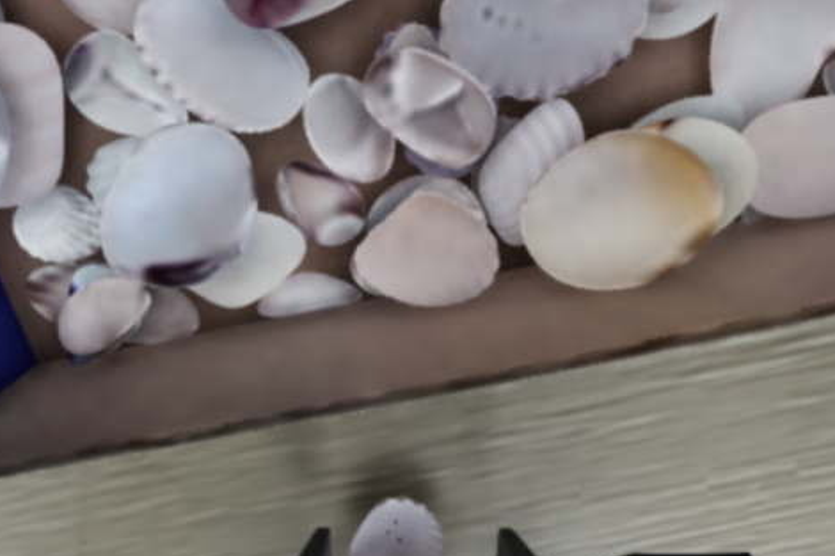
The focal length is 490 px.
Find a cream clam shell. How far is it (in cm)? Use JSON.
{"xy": [631, 224], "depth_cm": 8.9}
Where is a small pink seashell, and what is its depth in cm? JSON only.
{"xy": [404, 540], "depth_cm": 12.6}
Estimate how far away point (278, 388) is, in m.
0.078
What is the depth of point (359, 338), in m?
0.090
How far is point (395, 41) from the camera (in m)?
0.084
